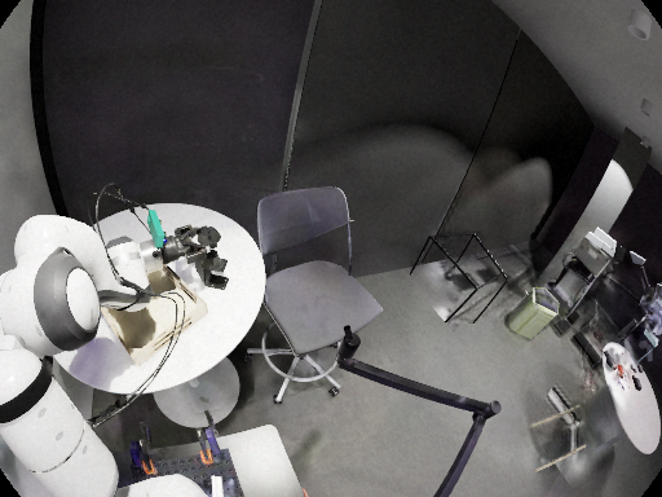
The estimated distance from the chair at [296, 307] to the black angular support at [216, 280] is seventeen inches.
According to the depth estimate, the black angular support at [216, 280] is thirty-four inches from the camera.
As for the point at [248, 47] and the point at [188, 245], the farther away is the point at [248, 47].
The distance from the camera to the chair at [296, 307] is forty-eight inches.
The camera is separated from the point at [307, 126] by fifty-seven inches.
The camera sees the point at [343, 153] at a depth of sixty-six inches.
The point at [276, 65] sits forty-five inches from the camera.
